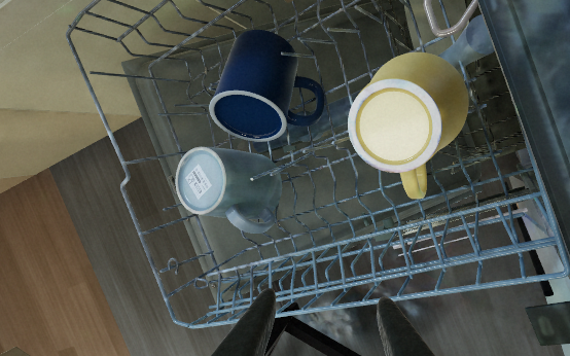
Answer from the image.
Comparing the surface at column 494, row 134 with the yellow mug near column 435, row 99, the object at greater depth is the surface at column 494, row 134.
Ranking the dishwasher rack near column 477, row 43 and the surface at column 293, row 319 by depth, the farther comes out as the surface at column 293, row 319.
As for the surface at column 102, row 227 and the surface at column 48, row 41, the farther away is the surface at column 102, row 227.
